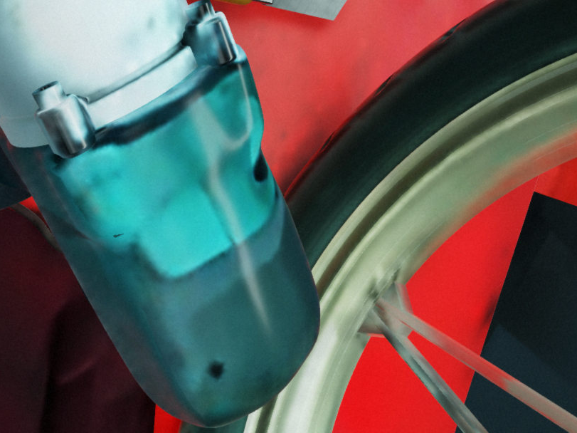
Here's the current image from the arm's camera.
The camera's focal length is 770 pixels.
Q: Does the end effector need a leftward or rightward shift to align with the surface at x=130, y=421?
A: Left.
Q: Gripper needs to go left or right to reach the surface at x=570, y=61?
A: Right.
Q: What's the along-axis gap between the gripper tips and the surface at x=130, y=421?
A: Approx. 24.8 centimeters.
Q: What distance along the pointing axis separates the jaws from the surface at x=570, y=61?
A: Approx. 27.7 centimeters.
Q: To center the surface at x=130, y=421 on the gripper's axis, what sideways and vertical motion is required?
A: 9.7 centimeters to the left, 24.6 centimeters down.
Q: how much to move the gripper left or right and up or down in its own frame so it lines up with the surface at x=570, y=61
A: 13.4 centimeters to the right, 3.9 centimeters down.
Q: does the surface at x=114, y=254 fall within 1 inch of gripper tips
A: Nope.
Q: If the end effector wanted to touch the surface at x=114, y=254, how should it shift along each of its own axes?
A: 4.1 centimeters to the left, 1.6 centimeters down, 6.4 centimeters forward.
